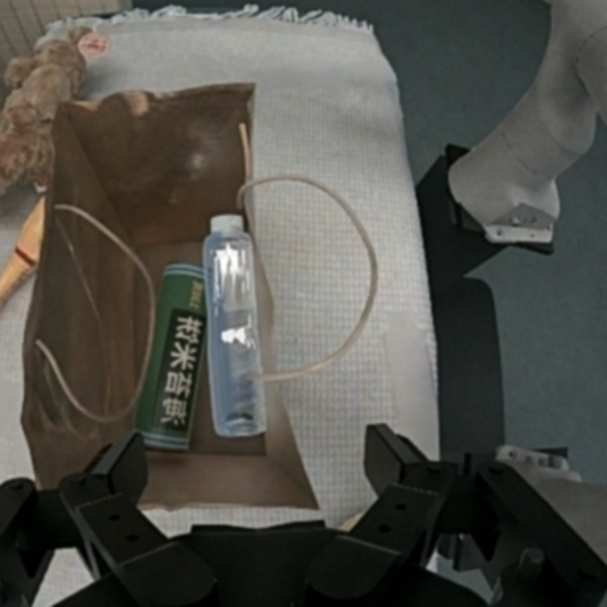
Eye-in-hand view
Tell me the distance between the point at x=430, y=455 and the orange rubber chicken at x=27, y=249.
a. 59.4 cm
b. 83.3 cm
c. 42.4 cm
a

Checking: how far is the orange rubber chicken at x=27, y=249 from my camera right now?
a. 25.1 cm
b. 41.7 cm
b

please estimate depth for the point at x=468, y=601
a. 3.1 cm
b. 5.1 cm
b

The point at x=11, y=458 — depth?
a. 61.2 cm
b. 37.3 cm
b

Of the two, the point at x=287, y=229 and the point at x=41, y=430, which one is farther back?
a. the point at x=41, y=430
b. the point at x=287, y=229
b

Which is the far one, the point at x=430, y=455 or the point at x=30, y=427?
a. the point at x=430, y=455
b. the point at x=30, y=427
a

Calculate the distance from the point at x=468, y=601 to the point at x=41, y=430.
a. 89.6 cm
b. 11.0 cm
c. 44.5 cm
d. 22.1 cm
d

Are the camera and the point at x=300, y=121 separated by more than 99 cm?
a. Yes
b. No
b

